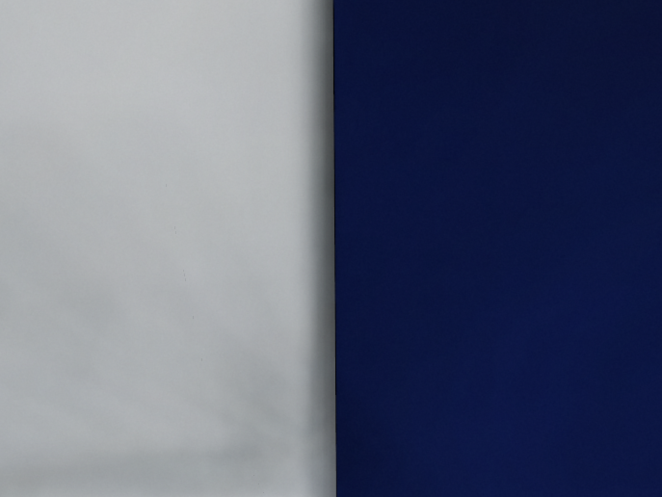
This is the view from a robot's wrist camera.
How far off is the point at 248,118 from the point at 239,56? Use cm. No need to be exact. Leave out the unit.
1

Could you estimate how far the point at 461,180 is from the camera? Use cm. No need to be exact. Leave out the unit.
16

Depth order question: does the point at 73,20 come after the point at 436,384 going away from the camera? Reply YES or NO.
NO

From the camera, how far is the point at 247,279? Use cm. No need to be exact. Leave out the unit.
17

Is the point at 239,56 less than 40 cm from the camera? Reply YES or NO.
YES

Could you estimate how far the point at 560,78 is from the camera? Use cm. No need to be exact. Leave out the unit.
15

